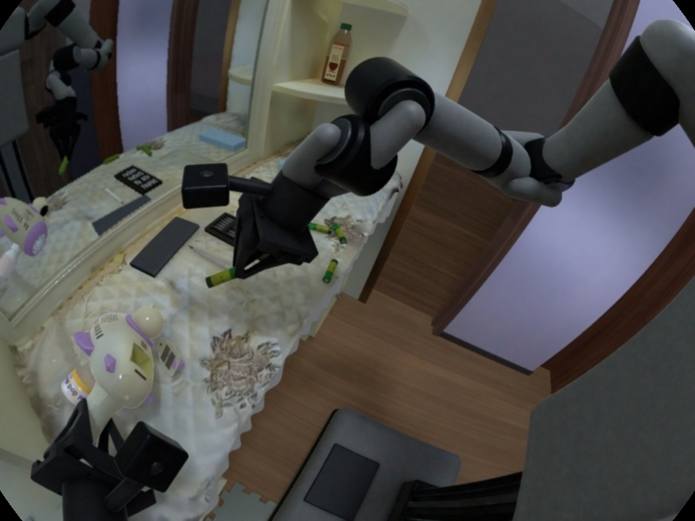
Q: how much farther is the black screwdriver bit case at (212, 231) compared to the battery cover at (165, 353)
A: 7.2 inches
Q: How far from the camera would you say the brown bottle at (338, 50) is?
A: 24.9 inches
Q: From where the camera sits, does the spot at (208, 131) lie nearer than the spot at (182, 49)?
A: no
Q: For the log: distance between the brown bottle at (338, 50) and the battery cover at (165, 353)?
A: 31.0 inches
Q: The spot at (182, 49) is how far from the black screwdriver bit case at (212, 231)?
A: 13.3 inches
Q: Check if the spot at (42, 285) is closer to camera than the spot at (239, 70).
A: yes
